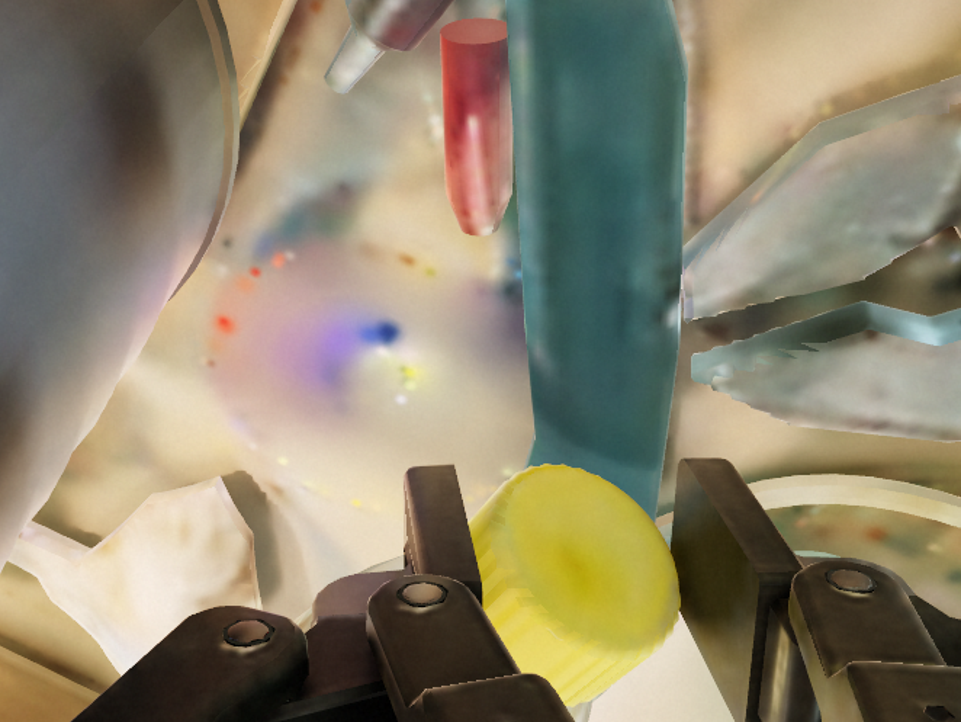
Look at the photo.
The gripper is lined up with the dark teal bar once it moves 0 inches right and 2 inches up.
